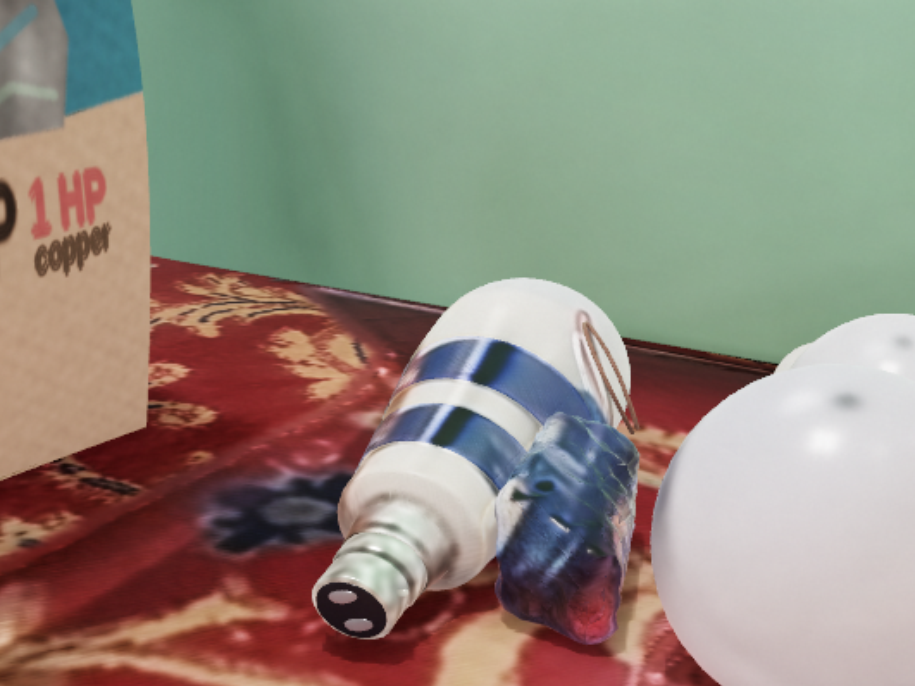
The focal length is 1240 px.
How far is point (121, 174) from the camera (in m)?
0.373
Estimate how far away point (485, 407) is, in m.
0.337
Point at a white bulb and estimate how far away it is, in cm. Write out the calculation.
Position in the image: (504, 386)
Endpoints: (365, 452), (637, 472)
Apparent size = sqrt((637 - 365)^2 + (472 - 452)^2) = 273 px
Physical size ≈ 7.4 cm
Depth = focal length * physical size / apparent size = 1240 * 7.4 / 273 = 33.6 cm
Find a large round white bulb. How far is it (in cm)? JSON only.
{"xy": [805, 586], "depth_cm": 24.9}
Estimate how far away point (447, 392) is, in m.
0.340
